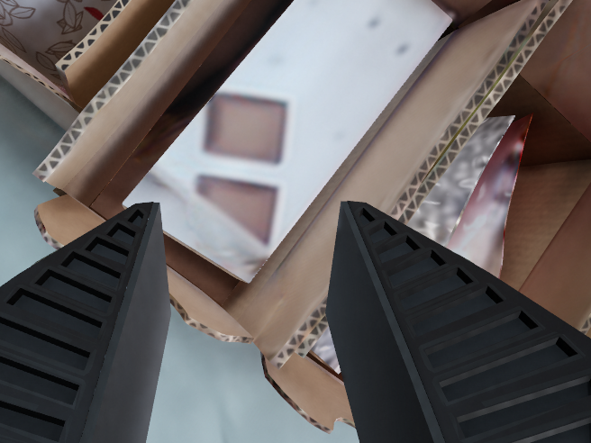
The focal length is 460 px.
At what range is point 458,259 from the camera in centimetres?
7.2

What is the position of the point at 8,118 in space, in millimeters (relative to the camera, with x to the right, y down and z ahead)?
(-210, -76, 316)

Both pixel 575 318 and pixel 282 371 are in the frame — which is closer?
pixel 282 371

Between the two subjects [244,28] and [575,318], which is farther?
[244,28]

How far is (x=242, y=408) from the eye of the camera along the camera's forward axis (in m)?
0.375

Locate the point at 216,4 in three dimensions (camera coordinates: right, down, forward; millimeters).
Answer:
(-38, -105, 221)

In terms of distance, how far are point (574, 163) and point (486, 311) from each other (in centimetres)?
30.1

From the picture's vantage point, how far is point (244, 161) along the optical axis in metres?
0.224

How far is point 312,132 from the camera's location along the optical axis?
23.6 centimetres

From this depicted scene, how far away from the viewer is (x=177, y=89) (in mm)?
313

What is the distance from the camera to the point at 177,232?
0.212m

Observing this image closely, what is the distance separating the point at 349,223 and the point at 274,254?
18.1 centimetres

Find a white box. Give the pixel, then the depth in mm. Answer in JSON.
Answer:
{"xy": [288, 158], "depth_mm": 232}

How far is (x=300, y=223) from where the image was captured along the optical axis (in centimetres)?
25.6

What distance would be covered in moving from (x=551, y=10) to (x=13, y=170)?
0.339 meters

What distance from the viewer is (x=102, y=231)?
71 millimetres

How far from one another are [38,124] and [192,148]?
181mm

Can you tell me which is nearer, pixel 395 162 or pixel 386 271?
pixel 386 271
